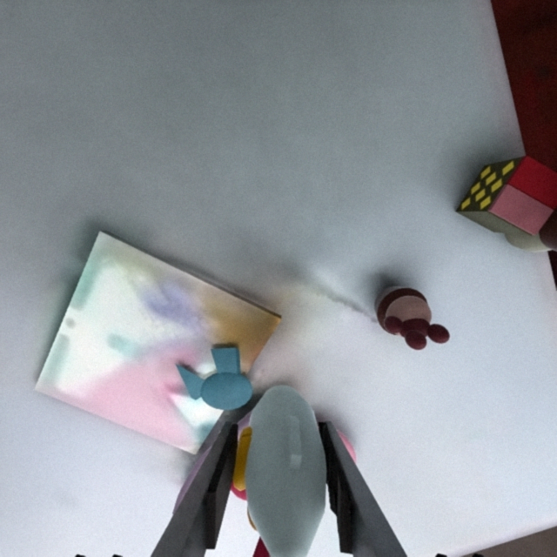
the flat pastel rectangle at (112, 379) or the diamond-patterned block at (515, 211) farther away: flat pastel rectangle
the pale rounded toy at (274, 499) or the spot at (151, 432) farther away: spot at (151, 432)
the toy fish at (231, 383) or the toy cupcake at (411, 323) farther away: toy fish
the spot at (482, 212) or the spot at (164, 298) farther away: spot at (164, 298)
